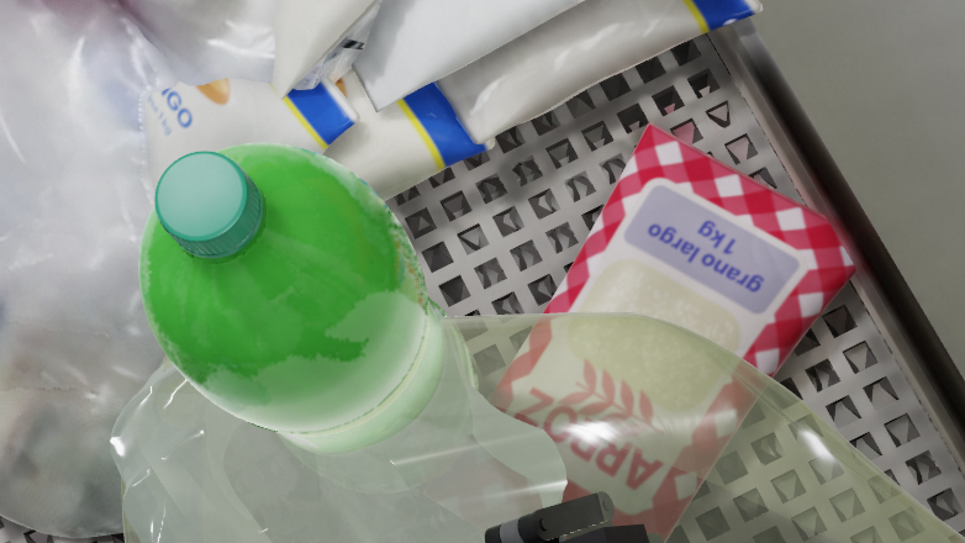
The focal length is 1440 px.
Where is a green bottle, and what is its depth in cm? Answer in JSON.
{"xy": [305, 304], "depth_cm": 48.5}
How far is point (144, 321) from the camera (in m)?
0.750
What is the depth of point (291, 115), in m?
0.726
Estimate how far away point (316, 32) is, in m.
0.716
